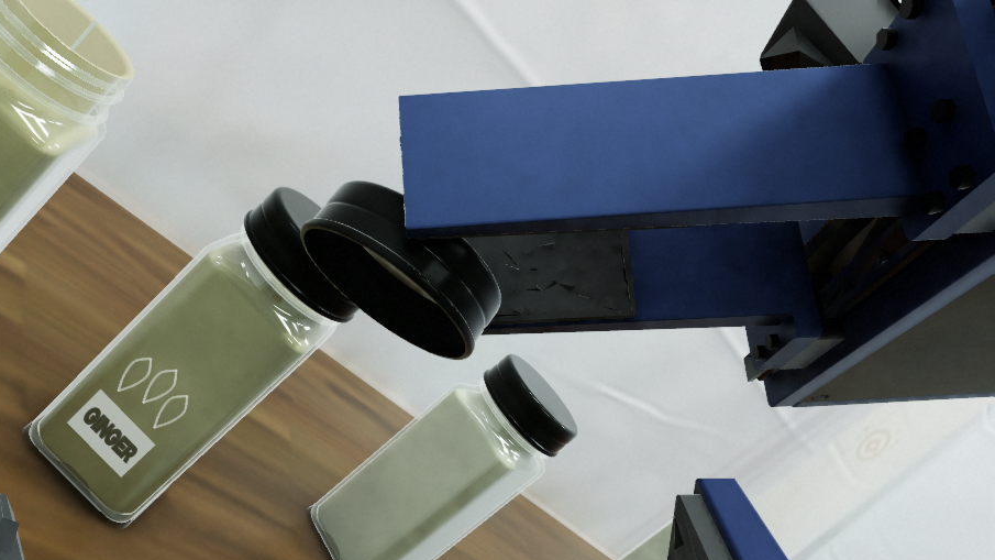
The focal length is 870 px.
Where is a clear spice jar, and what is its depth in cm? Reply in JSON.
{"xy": [221, 326], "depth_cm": 23.1}
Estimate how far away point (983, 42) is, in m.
0.134
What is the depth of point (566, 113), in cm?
15.3
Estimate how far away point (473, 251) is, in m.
0.158
